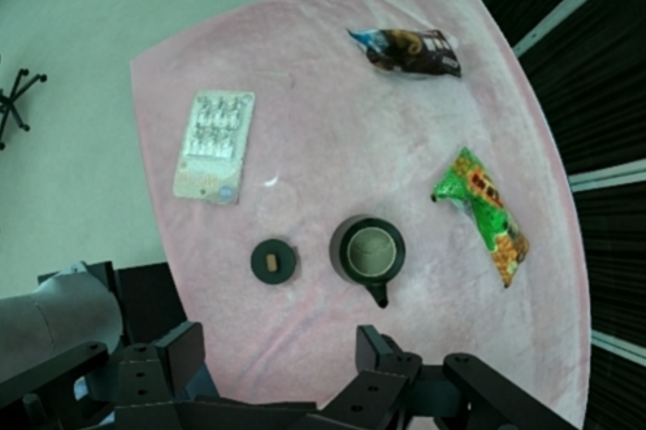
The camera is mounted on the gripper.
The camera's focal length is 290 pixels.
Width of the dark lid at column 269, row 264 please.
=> 6.0 cm.
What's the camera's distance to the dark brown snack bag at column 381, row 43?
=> 35.4 cm.
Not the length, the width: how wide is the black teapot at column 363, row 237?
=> 9.5 cm.
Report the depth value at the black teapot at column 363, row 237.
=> 38.1 cm.
